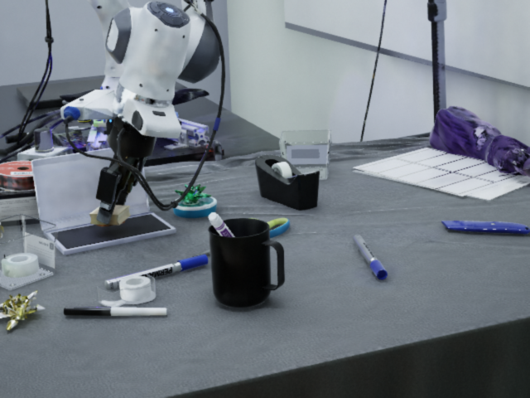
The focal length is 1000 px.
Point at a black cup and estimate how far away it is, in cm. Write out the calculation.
Pixel: (233, 283)
Edges: (244, 218), (251, 306)
Apparent size = √((251 - 244)² + (306 - 218)²) = 88 px
True size ≈ 12.5 cm
Distance from the camera = focal length × true size / apparent size = 1000 × 12.5 / 88 = 142.0 cm
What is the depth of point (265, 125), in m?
3.573
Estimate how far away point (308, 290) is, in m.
1.399
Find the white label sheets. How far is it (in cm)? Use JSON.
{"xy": [447, 171], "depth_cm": 192.7}
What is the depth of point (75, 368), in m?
1.196
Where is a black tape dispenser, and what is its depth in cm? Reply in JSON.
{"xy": [273, 174], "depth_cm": 178.6}
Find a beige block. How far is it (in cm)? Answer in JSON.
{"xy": [118, 210], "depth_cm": 163.5}
